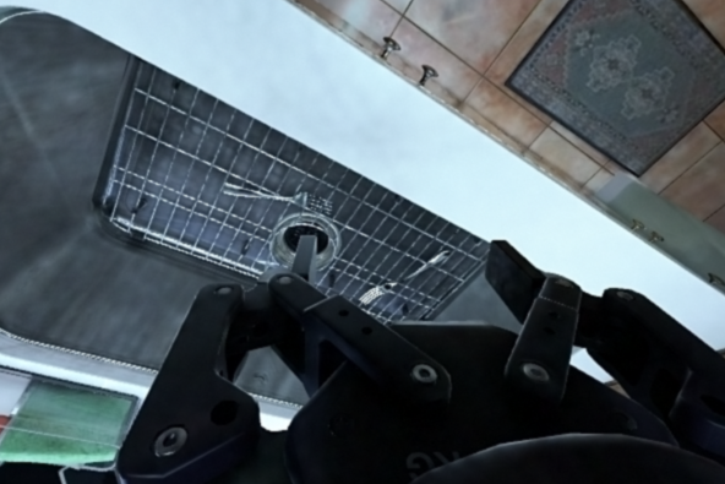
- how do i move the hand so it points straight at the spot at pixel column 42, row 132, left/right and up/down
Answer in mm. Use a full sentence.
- In the wrist camera view, aligning the jaws with the spot at pixel column 42, row 132 takes a move of 348 mm left and 34 mm up.
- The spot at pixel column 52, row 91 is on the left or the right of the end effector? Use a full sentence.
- The lateral correction needed for the spot at pixel column 52, row 91 is to the left.
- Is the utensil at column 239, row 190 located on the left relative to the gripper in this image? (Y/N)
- Y
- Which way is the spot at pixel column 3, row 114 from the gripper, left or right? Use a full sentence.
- To bring the tool in line with the spot at pixel column 3, row 114, nudge it left.
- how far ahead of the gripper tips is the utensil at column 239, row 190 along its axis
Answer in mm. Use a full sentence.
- The remaining forward travel before the fingers are even with the utensil at column 239, row 190 is 368 mm.
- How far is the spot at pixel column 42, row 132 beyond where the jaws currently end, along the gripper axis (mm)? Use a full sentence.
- The fingertips would come level with the spot at pixel column 42, row 132 after a forward move of 219 mm.
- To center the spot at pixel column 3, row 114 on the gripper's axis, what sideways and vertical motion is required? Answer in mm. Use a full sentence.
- It's 332 mm left and 56 mm up in the gripper's frame.
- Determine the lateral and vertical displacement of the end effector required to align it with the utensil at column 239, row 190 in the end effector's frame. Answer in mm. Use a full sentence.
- It's 198 mm left and 78 mm down in the gripper's frame.
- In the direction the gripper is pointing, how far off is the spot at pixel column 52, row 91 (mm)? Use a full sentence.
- The spot at pixel column 52, row 91 lies ahead of the gripper tips, along the gripper axis, by 214 mm.
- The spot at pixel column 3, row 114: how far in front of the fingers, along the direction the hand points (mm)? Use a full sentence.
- Measured along the approach axis, the fingertips are short of the spot at pixel column 3, row 114 by 167 mm.
